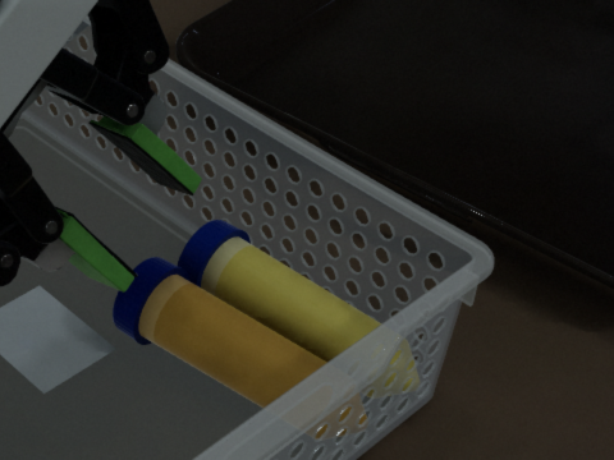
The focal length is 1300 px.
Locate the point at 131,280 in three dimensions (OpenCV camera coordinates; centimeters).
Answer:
(-6.2, 1.8, 45.9)

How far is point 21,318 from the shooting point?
1.738 ft

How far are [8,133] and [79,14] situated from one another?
0.118 m

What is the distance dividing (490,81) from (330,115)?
3.63 inches

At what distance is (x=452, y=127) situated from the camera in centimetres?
64.8

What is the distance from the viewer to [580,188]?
0.616m

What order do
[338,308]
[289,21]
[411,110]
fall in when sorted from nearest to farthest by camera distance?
1. [338,308]
2. [411,110]
3. [289,21]

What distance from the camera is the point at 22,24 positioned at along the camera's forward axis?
0.956 ft

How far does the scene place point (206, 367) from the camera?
49.5cm

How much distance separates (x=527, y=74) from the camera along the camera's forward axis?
0.688m

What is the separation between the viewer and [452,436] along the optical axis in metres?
0.500

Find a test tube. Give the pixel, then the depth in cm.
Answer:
[188,313], 49.8 cm

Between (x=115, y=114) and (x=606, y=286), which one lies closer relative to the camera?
(x=115, y=114)

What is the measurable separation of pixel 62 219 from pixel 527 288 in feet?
0.740

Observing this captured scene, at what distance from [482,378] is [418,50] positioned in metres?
0.237

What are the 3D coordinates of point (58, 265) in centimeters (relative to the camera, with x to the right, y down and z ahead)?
(-8.4, 1.2, 43.9)

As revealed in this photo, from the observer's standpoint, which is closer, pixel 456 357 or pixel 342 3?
pixel 456 357

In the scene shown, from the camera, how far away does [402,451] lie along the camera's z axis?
19.39 inches
